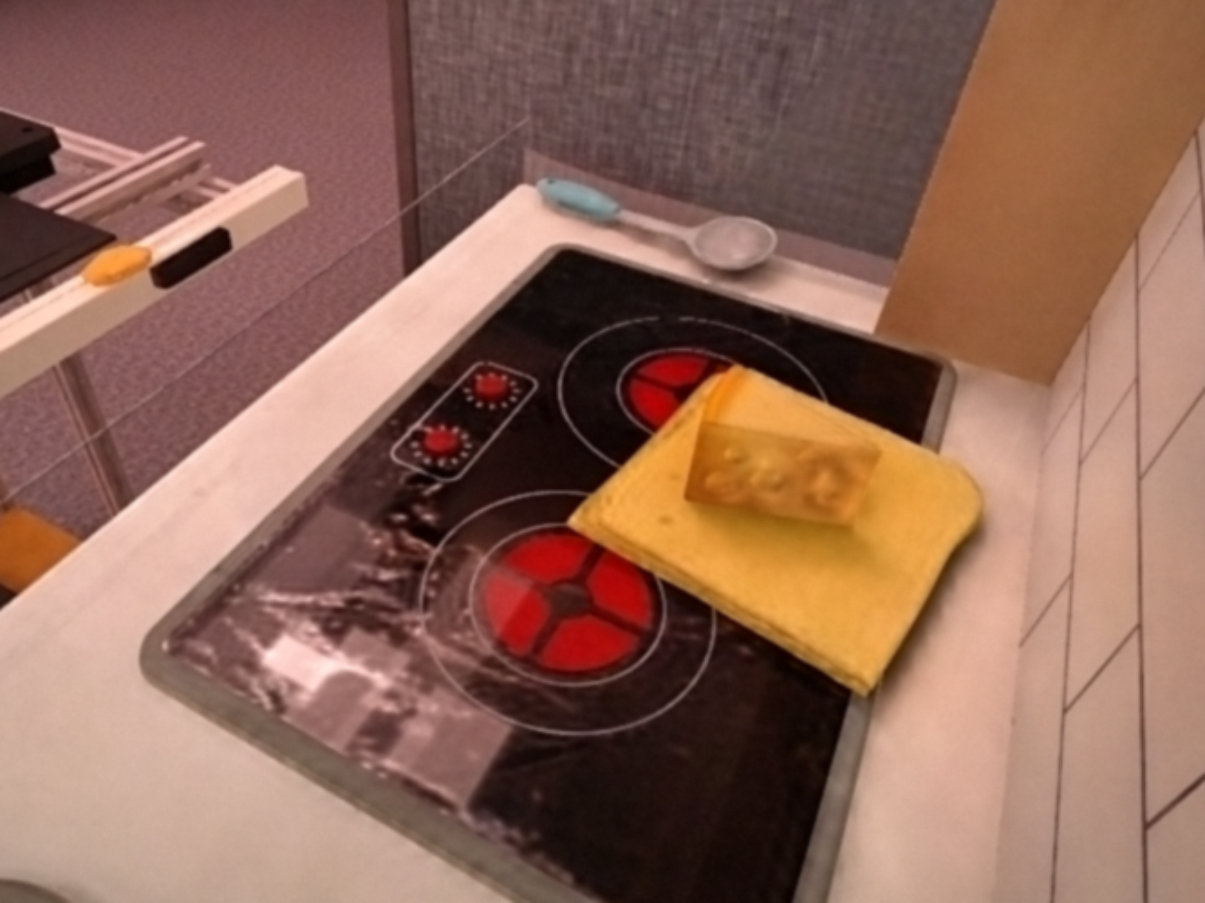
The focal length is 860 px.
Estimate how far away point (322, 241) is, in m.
1.66
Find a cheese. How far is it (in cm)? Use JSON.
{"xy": [819, 474], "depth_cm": 27.1}
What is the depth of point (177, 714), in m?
0.24
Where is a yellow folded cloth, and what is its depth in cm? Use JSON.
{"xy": [808, 580], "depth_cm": 26.7}
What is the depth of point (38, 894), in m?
0.20
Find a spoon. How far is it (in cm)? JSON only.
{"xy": [756, 239], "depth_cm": 42.5}
